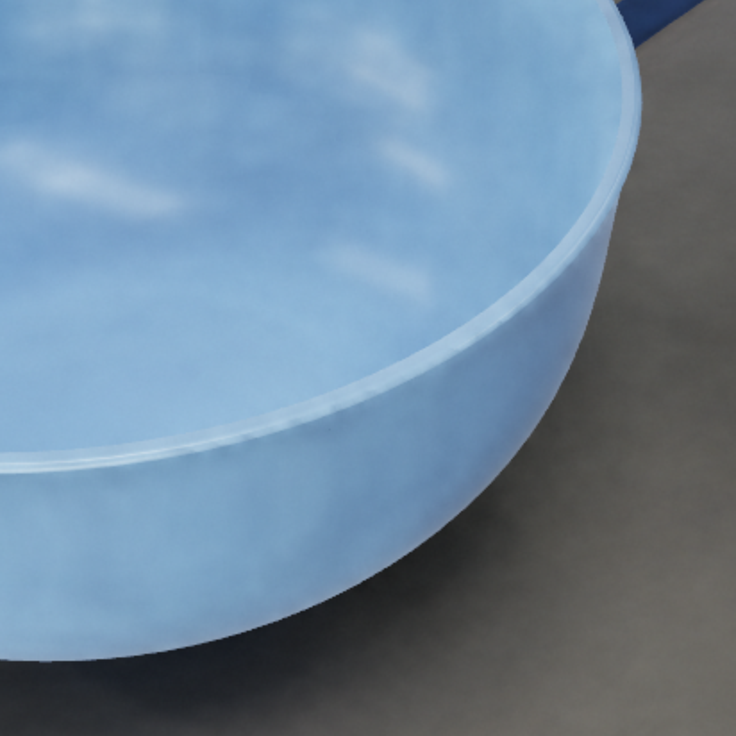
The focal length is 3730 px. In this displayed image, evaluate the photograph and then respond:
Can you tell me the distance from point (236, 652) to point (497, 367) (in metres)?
0.06

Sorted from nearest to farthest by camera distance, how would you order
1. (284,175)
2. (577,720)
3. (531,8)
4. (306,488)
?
(306,488), (577,720), (531,8), (284,175)

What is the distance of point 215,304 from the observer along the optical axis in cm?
48.8

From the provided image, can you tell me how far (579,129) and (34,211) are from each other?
0.08 m

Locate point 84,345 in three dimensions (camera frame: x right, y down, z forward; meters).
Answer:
(-0.037, -0.003, 0.484)

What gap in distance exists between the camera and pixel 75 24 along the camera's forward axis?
0.50 meters

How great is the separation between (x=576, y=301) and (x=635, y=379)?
64mm

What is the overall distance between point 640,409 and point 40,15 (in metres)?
0.10

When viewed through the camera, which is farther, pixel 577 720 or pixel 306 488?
pixel 577 720

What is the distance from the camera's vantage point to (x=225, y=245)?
1.621 ft

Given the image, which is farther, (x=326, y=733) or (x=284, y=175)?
(x=284, y=175)

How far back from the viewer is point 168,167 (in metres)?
0.50

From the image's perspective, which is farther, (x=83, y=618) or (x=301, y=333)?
(x=301, y=333)

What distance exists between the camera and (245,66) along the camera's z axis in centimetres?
49.8

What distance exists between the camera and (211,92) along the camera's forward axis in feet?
1.64

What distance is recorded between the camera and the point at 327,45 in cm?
49.3

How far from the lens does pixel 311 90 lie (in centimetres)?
49.5

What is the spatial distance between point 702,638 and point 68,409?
87mm

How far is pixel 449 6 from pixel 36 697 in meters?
0.10

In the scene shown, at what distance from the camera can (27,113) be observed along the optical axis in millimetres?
500

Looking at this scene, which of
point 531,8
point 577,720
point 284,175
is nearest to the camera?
point 577,720

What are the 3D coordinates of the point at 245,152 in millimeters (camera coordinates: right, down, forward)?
(-16, -29, 498)

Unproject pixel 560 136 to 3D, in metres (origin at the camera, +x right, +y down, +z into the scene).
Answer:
(0.024, -0.029, 0.462)
